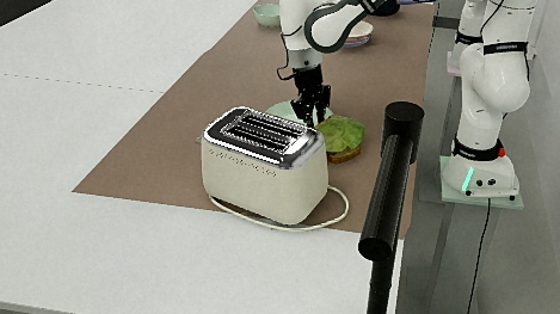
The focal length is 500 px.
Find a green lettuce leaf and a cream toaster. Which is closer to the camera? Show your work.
Green lettuce leaf: pixel (348, 130), depth ~ 133.8 cm
Cream toaster: pixel (260, 173), depth ~ 104.3 cm
Comparison: 104.3 < 133.8
Closer to the camera: cream toaster
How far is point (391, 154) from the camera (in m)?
0.563
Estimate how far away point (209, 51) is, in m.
1.797
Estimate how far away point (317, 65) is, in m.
1.289
